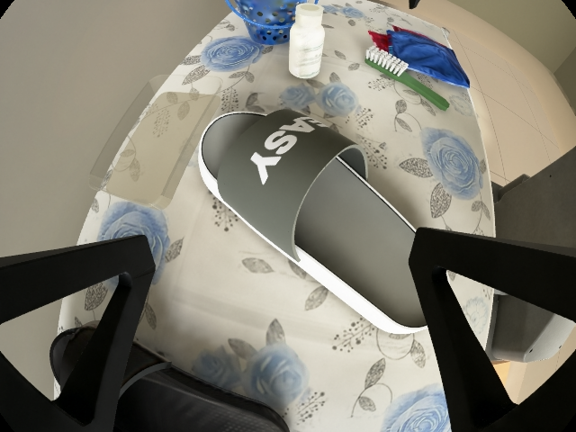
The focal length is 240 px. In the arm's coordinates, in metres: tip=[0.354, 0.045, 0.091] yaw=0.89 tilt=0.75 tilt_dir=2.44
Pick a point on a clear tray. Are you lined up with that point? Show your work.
Clear tray: at (141, 152)
Going straight down, the gripper lands at: (281, 279)
Offset right in the picture ~ -0.170 m
Offset up in the picture ~ 0.137 m
Picture right, in the arm's axes = (cos(yaw), sin(yaw)) = (cos(0.89), sin(0.89)) = (0.629, 0.777)
Picture up, in the arm's axes = (-sin(yaw), cos(yaw)) = (-0.777, 0.629)
Move = offset right * picture right + offset up * picture up = -0.170 * (0.629, 0.777) + 0.137 * (-0.777, 0.629) = (-0.213, -0.046) m
New position = tip + move = (0.354, 0.045) + (-0.213, -0.046) = (0.141, -0.001) m
Distance to move = sqrt((-0.213)**2 + (-0.046)**2) = 0.218 m
Lined up (within 0.02 m)? 0.218 >= 0.02, so no
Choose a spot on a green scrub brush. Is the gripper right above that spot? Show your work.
Green scrub brush: at (382, 60)
Going straight down, the gripper lands at: (281, 279)
Offset right in the picture ~ 0.144 m
Offset up in the picture ~ 0.298 m
Picture right, in the arm's axes = (cos(yaw), sin(yaw)) = (cos(0.89), sin(0.89)) = (0.629, 0.777)
Picture up, in the arm's axes = (-sin(yaw), cos(yaw)) = (-0.777, 0.629)
Move = offset right * picture right + offset up * picture up = 0.144 * (0.629, 0.777) + 0.298 * (-0.777, 0.629) = (-0.141, 0.299) m
New position = tip + move = (0.354, 0.045) + (-0.141, 0.299) = (0.213, 0.344) m
Distance to move = sqrt((-0.141)**2 + 0.299**2) = 0.331 m
Lined up (within 0.02 m)? 0.331 >= 0.02, so no
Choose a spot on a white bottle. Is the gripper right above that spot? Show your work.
White bottle: at (310, 45)
Going straight down, the gripper lands at: (281, 279)
Offset right in the picture ~ 0.030 m
Offset up in the picture ~ 0.254 m
Picture right, in the arm's axes = (cos(yaw), sin(yaw)) = (cos(0.89), sin(0.89)) = (0.629, 0.777)
Picture up, in the arm's axes = (-sin(yaw), cos(yaw)) = (-0.777, 0.629)
Move = offset right * picture right + offset up * picture up = 0.030 * (0.629, 0.777) + 0.254 * (-0.777, 0.629) = (-0.178, 0.183) m
New position = tip + move = (0.354, 0.045) + (-0.178, 0.183) = (0.176, 0.228) m
Distance to move = sqrt((-0.178)**2 + 0.183**2) = 0.255 m
Lined up (within 0.02 m)? 0.255 >= 0.02, so no
